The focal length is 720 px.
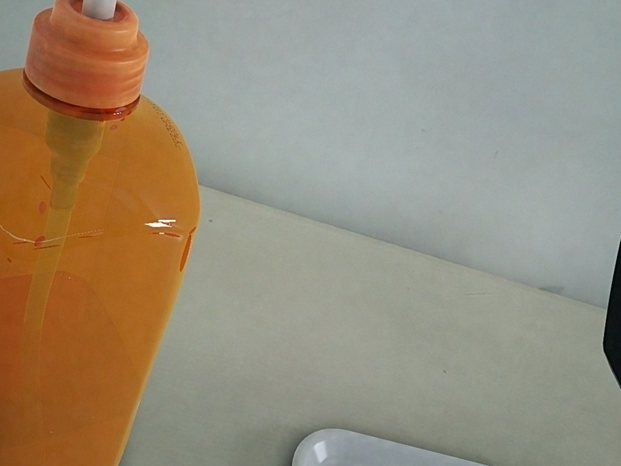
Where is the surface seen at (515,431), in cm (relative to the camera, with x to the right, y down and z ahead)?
(14.1, 13.7, 49.3)

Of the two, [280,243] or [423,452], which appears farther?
[280,243]

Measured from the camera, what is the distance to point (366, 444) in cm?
42.4

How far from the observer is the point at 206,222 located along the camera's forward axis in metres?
0.55

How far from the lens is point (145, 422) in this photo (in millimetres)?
399

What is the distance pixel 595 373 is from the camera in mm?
575

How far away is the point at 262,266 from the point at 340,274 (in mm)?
65

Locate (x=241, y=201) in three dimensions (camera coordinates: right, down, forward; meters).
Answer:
(-0.057, -0.026, 0.590)

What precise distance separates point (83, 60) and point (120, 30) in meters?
0.01

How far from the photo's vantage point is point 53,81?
212 mm

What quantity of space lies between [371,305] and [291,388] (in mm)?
116

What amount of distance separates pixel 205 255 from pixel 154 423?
0.15 m

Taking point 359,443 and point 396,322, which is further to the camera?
point 396,322

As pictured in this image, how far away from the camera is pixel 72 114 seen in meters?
0.22

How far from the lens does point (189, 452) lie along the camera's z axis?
394 mm

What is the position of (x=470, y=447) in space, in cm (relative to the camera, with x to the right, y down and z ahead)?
(10.4, 14.0, 46.7)

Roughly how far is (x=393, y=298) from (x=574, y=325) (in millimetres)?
175

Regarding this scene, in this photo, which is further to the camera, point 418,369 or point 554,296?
point 554,296

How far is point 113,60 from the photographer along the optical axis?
0.21m

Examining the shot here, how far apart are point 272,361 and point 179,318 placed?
67 mm

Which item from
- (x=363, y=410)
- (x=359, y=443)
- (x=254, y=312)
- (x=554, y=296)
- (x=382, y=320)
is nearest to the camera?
(x=359, y=443)

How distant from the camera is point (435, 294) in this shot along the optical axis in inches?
22.96

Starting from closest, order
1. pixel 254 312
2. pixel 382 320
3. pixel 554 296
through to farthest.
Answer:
pixel 254 312
pixel 382 320
pixel 554 296
